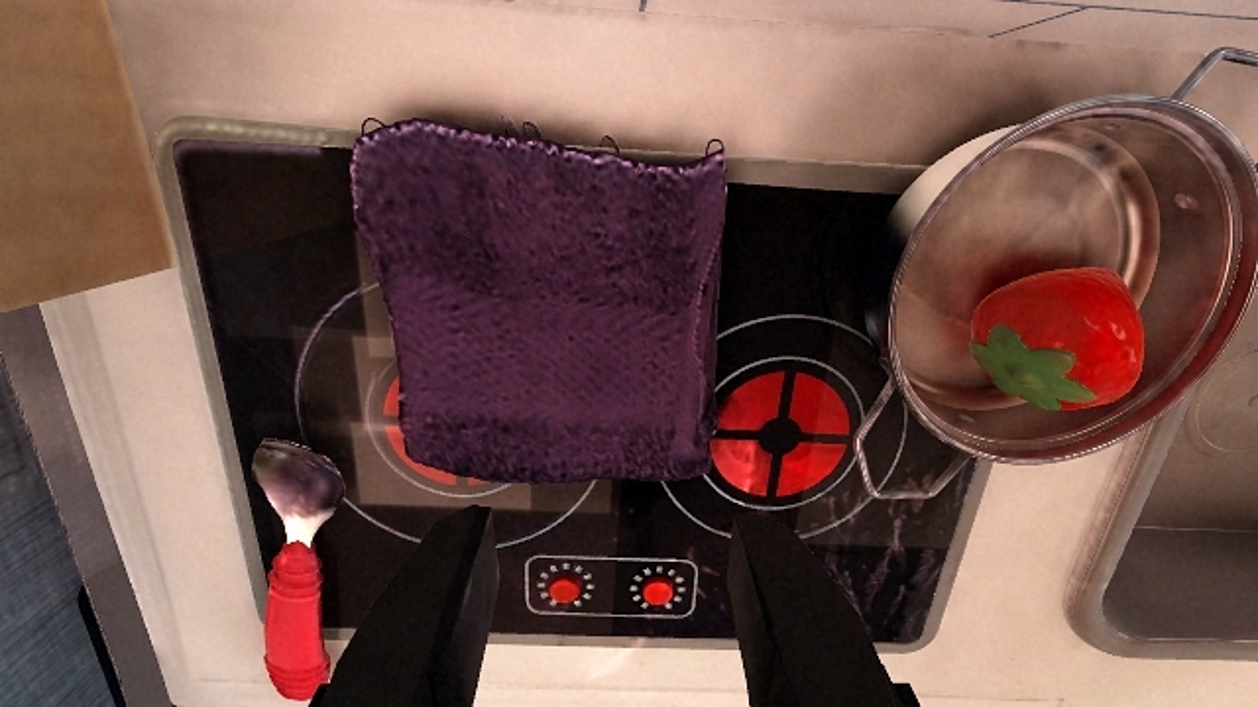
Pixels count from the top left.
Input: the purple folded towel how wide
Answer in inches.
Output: approximately 3.9 inches
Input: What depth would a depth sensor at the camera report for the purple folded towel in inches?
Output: approximately 6.6 inches
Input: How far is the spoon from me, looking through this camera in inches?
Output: approximately 8.0 inches
